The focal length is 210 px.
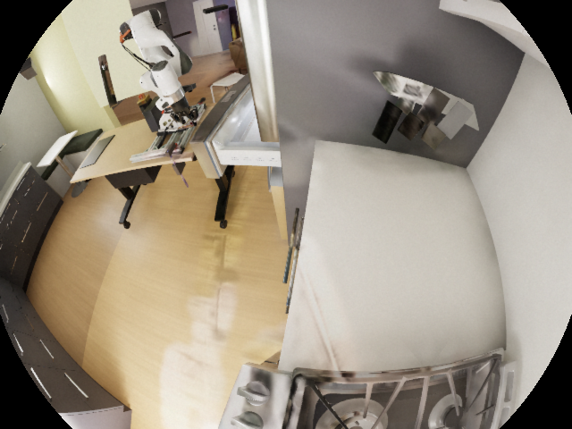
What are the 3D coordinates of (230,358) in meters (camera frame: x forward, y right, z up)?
(1.037, -0.343, -0.886)

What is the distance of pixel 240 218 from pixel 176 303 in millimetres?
809

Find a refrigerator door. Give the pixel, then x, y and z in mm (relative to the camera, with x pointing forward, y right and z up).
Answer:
[251,42], at (434, -95, 476)

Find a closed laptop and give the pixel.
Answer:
(98, 150)

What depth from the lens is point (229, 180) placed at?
1.620 metres

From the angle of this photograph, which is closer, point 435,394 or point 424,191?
point 435,394

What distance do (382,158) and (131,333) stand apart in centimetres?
187.8

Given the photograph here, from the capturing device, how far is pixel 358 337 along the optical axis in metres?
0.351

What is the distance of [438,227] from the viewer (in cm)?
47.3

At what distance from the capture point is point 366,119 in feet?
1.866

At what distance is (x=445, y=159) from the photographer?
602mm

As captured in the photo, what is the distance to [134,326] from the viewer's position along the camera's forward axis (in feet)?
3.643

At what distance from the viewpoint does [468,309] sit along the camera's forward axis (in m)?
0.340

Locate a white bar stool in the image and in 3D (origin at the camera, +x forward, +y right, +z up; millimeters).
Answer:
(231, 80), at (2146, -666, 1645)

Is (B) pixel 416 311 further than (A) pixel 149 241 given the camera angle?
No

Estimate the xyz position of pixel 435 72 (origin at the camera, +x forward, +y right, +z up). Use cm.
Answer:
(37.3, 41.1, 38.9)

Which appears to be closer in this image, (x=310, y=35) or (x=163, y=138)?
(x=310, y=35)

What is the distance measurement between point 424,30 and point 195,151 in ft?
3.162

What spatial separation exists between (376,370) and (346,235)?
315 millimetres

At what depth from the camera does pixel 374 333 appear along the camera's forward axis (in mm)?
351
